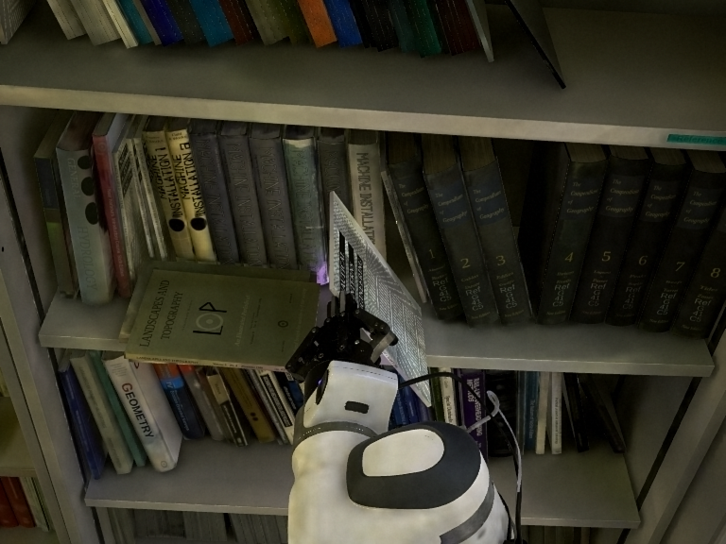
The actual distance between the dark volume located at x=568, y=218 and the tall rose book located at x=107, y=136 is close to 599 mm.
The range from the camera to pixel x=402, y=348 is 1083 mm.
As far as I can tell, the dark volume located at x=568, y=218 is 1127 mm from the camera.
Looking at pixel x=270, y=420 and the tall rose book located at x=107, y=136, what sits nearer the lens is the tall rose book located at x=107, y=136.
